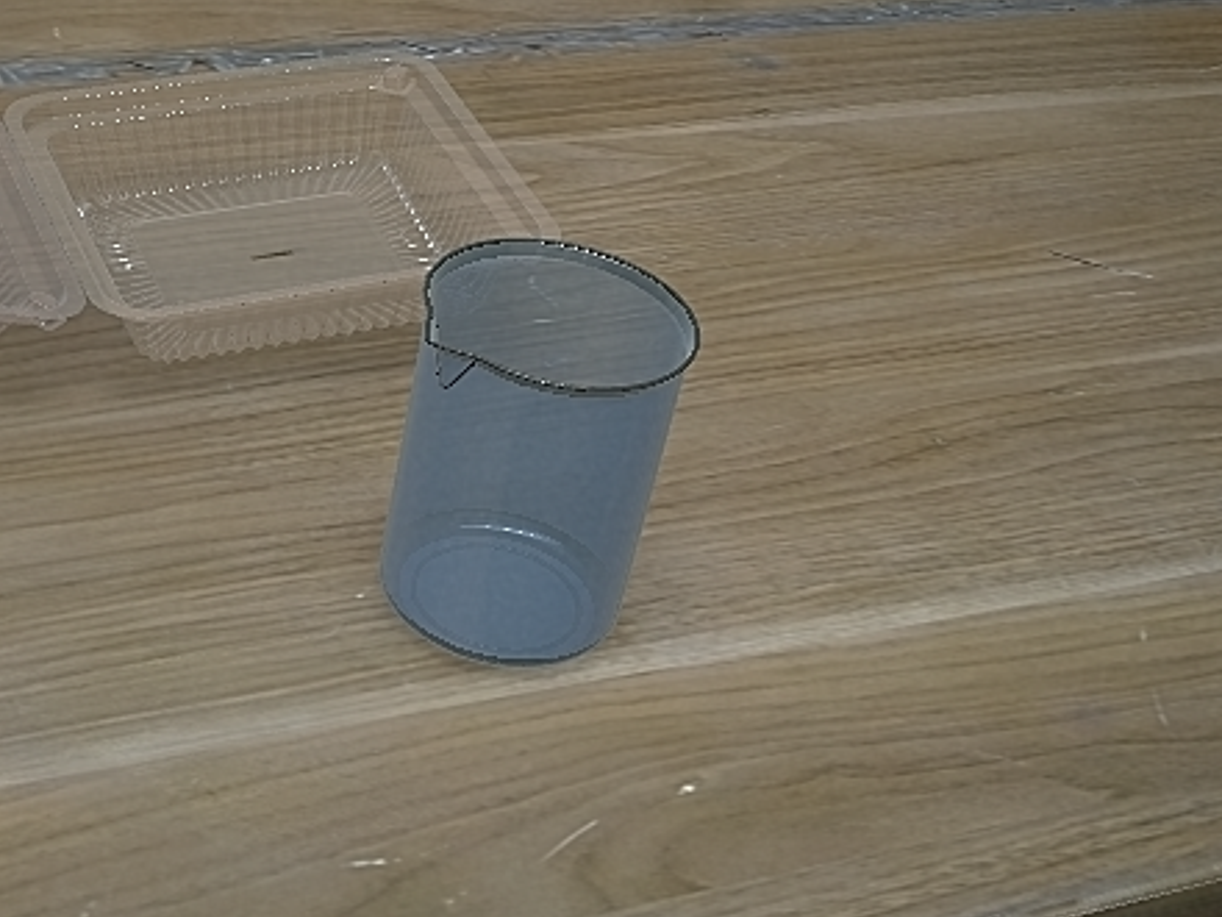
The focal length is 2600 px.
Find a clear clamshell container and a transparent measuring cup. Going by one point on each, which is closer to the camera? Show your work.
Clear clamshell container: at (159, 190), depth ~ 87.3 cm
Transparent measuring cup: at (515, 529), depth ~ 66.5 cm
Compare the depths: 66.5 < 87.3
Closer: transparent measuring cup
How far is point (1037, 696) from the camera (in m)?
0.72
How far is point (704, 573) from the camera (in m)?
0.75
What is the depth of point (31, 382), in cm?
77.4
